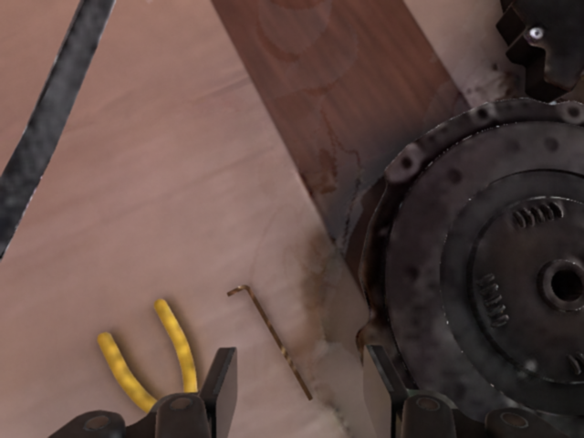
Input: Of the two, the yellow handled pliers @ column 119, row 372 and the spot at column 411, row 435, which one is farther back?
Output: yellow handled pliers @ column 119, row 372
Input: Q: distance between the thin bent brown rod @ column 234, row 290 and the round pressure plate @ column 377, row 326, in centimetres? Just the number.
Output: 10.2
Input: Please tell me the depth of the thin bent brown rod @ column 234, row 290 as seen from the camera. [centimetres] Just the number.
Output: 25.6
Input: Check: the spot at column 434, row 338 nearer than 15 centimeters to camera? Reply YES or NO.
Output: NO
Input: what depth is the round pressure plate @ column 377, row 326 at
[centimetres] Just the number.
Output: 21.7
